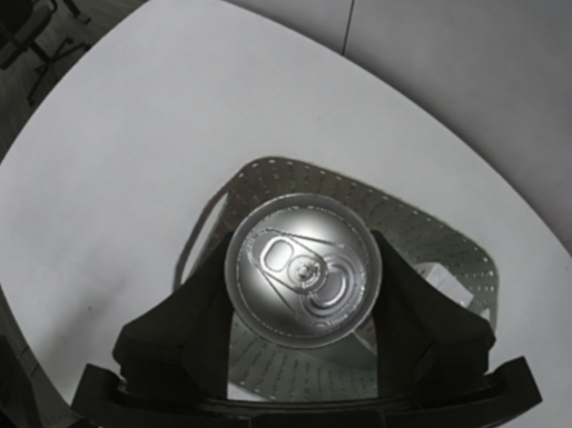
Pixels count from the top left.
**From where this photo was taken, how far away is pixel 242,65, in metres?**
~0.307 m

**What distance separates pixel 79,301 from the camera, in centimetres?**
~25.3 cm

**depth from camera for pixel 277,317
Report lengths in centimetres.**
~9.0 cm

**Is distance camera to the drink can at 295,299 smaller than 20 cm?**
Yes

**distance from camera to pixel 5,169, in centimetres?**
~30.6 cm

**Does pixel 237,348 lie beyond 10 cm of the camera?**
Yes

